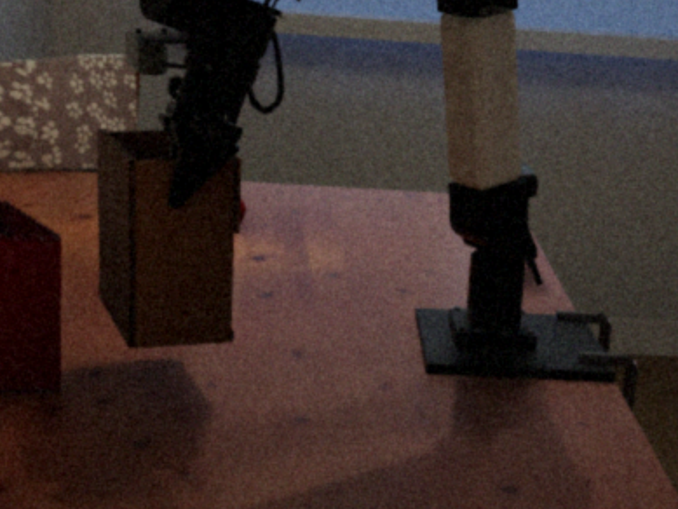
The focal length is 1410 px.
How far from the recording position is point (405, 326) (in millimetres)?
1633

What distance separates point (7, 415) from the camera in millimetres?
1313

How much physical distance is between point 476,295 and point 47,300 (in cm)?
46.4

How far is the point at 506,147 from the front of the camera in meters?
1.474

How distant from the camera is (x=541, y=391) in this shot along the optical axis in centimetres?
144.7

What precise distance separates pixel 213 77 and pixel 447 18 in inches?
11.50

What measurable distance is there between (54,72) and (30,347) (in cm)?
102.1

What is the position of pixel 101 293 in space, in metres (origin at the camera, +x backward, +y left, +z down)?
(-1.453, 0.239, 0.040)

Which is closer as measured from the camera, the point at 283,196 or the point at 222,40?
the point at 222,40

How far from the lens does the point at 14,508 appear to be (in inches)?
44.43

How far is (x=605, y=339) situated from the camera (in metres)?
1.647

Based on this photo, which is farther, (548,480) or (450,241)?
(450,241)

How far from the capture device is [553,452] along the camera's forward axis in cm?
129.1

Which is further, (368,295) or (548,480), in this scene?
(368,295)

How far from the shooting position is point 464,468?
4.088 feet

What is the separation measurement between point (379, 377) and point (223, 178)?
0.930 ft

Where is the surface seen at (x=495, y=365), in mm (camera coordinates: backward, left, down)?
(-1483, -166, 117)

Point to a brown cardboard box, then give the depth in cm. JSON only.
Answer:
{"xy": [162, 253], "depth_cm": 132.2}
